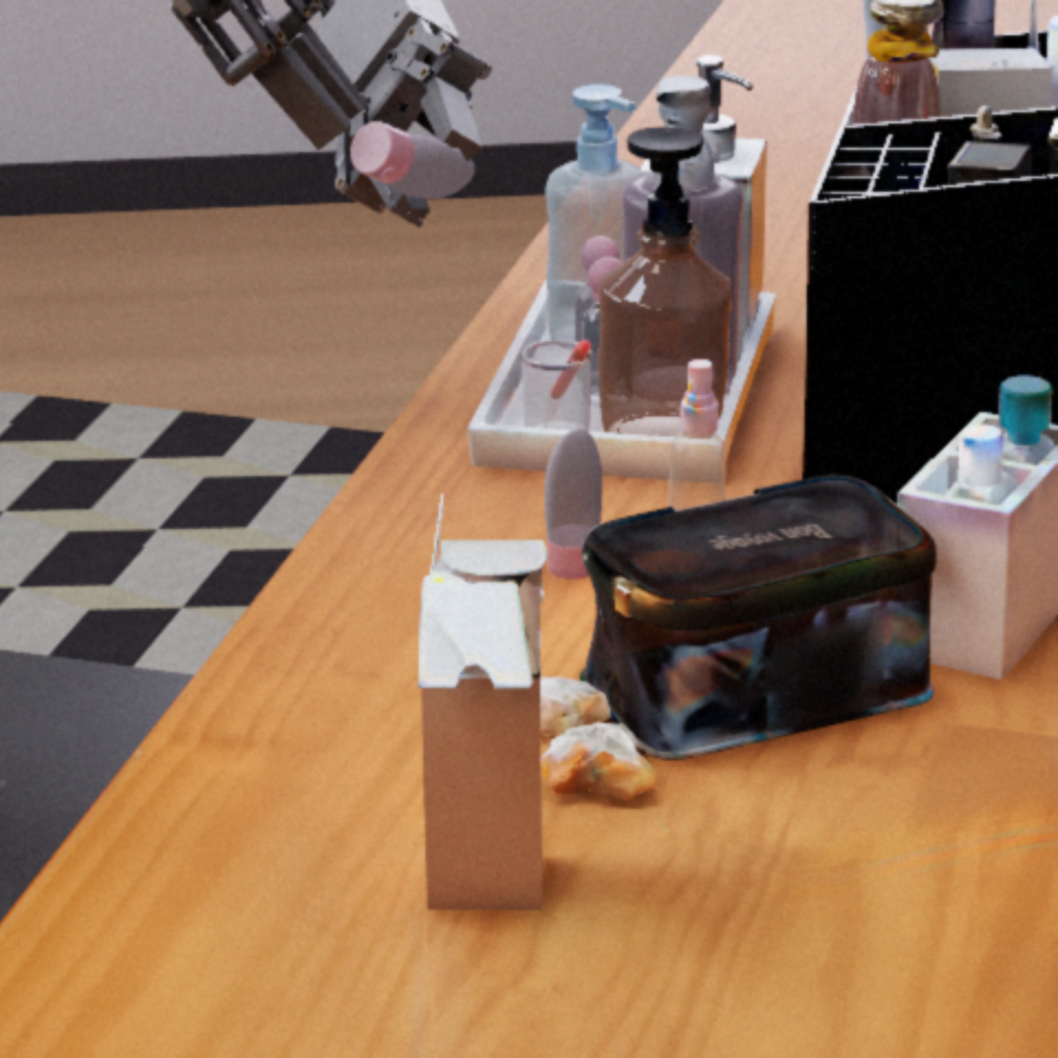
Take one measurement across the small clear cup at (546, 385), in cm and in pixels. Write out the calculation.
Real span ~ 4.1 cm
Opposite edges: (522, 385), (590, 385)
Span in pixels = 590 - 522 = 68 px
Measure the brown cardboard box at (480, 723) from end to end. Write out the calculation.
Real span ~ 17.7 cm
Opposite edges: (477, 910), (484, 540)
Span in pixels = sqrt((484 - 477)**2 + (910 - 540)**2) = 370 px
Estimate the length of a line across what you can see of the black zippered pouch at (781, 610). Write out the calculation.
Real span ~ 18.5 cm
Opposite edges: (588, 651), (931, 579)
Span in pixels = sqrt((931 - 588)**2 + (651 - 579)**2) = 350 px
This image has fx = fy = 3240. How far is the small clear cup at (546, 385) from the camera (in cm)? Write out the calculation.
Distance from the camera = focal length * real span / span in pixels = 3240 * 4.1 / 68 = 195.4 cm
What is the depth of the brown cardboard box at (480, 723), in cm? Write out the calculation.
Distance from the camera = focal length * real span / span in pixels = 3240 * 17.7 / 370 = 155.0 cm
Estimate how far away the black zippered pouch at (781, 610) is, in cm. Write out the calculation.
Distance from the camera = focal length * real span / span in pixels = 3240 * 18.5 / 350 = 171.3 cm
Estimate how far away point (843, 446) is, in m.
1.92
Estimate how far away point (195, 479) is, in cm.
380.8
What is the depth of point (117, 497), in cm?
377.1
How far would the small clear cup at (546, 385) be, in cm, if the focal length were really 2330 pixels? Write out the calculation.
Distance from the camera = focal length * real span / span in pixels = 2330 * 4.1 / 68 = 140.5 cm
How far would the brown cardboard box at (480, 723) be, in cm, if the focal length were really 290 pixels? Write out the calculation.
Distance from the camera = focal length * real span / span in pixels = 290 * 17.7 / 370 = 13.9 cm
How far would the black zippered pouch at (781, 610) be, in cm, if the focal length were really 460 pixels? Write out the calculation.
Distance from the camera = focal length * real span / span in pixels = 460 * 18.5 / 350 = 24.3 cm
